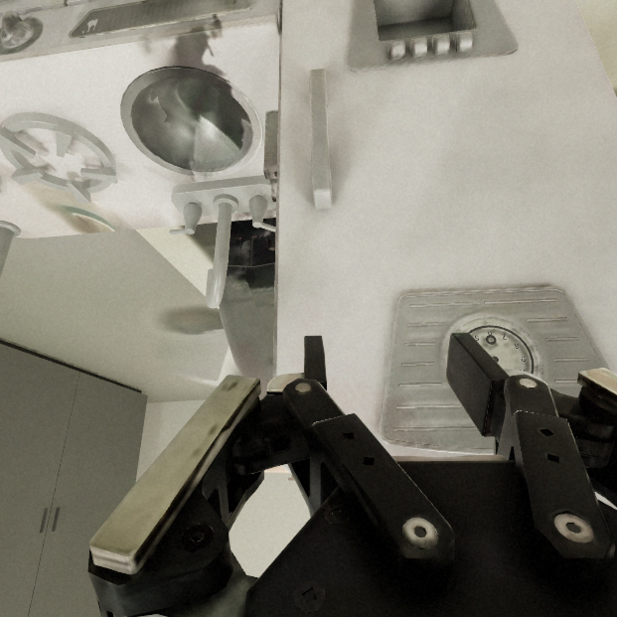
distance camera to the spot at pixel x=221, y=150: 57 centimetres
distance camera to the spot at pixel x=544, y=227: 27 centimetres
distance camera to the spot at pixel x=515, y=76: 32 centimetres
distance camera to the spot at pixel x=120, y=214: 66 centimetres
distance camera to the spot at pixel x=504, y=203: 28 centimetres
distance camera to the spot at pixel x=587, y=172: 28 centimetres
